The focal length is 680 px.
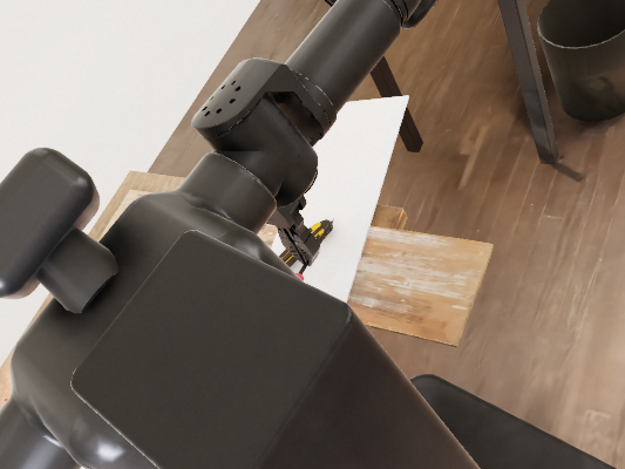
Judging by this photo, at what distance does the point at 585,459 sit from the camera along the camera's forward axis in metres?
1.266

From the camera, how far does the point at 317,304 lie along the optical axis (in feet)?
1.446

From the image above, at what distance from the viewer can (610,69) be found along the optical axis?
1909 millimetres

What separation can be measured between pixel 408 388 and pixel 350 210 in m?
0.819

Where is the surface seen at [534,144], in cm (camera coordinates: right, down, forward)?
(70.4, -28.5, 215.3)

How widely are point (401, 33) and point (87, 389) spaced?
2524 mm

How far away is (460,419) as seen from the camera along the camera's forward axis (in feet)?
4.620

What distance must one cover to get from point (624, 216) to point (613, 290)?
23.6cm

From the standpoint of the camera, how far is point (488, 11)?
2615 mm

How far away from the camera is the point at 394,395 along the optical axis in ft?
1.624

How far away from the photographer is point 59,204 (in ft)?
2.103

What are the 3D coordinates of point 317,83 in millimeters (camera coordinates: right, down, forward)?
(5, -168, 758)

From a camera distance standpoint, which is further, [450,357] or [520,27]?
[450,357]

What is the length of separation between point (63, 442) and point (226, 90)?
0.386 meters

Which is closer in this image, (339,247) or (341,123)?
(339,247)

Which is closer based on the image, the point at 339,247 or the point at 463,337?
the point at 339,247

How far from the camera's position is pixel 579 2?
2.034m

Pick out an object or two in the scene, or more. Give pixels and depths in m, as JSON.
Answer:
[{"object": "worn wooden plank", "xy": [393, 293], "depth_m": 1.170}]
